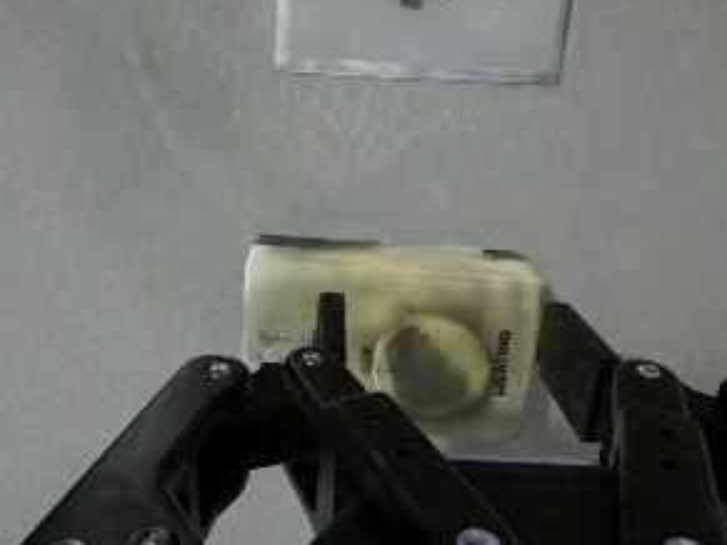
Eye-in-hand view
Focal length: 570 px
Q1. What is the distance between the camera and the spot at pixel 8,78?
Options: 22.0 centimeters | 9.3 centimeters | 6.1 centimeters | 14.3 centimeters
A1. 22.0 centimeters

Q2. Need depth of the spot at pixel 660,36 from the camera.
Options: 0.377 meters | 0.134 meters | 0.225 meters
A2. 0.225 meters

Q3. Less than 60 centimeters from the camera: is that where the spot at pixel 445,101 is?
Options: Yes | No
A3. Yes

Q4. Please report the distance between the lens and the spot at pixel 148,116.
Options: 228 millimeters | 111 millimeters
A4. 228 millimeters

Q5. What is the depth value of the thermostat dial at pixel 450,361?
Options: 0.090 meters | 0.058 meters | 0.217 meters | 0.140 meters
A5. 0.217 meters

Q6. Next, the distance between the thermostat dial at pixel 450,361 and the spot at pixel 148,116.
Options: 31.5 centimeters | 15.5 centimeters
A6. 15.5 centimeters

